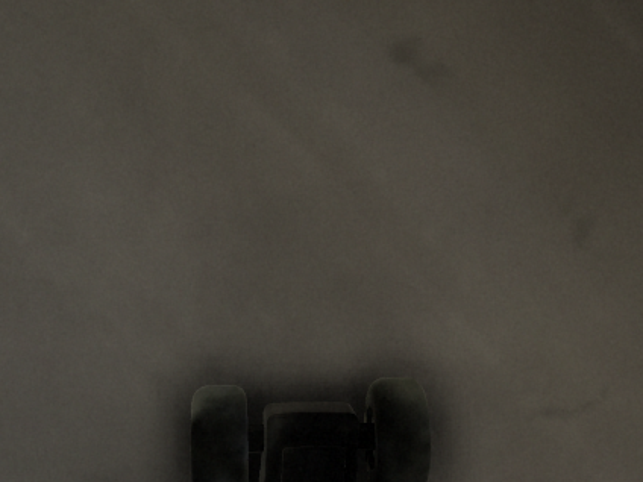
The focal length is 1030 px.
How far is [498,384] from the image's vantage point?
122 millimetres

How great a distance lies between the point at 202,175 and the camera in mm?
117

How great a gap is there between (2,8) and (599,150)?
70 mm

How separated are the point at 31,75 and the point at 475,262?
0.054 metres

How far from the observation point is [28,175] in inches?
4.55

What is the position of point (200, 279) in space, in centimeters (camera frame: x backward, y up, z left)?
(-11.8, -0.4, 1.4)

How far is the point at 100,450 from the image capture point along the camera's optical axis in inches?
4.65

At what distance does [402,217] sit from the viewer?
0.120 m

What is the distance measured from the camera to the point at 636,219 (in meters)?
0.122

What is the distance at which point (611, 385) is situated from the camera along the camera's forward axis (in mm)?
123

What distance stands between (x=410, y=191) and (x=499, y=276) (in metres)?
0.015

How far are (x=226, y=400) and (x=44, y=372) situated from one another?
0.023 meters

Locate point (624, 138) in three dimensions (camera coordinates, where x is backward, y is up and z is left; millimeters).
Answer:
(-122, 12, -36)

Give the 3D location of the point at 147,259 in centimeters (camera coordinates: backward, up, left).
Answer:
(-11.7, -0.2, 2.0)

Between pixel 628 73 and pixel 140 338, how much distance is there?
0.213ft

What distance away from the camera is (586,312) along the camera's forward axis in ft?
0.402

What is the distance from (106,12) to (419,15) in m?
0.035

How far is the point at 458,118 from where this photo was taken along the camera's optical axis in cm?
12.0
